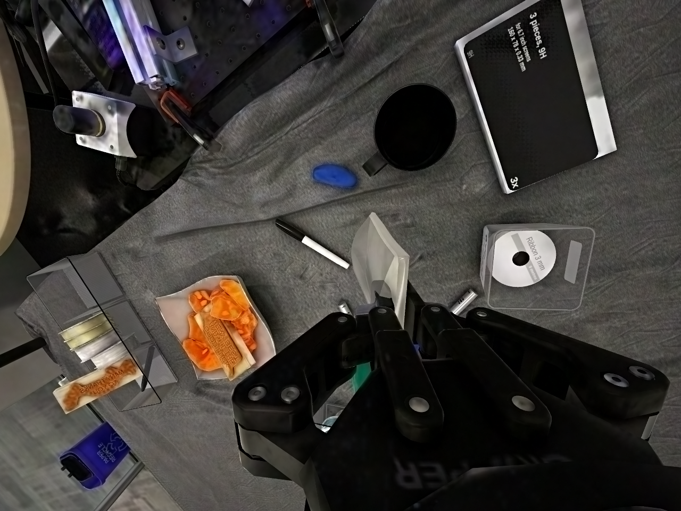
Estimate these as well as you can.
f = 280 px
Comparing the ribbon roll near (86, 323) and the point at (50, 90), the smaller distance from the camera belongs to the ribbon roll near (86, 323).
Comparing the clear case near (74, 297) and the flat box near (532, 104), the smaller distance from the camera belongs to the flat box.
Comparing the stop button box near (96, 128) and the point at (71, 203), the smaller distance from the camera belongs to the stop button box near (96, 128).
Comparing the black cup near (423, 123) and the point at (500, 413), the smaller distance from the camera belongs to the point at (500, 413).
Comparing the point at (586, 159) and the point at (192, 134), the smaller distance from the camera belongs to the point at (586, 159).
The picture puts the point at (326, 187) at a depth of 42.1 cm.
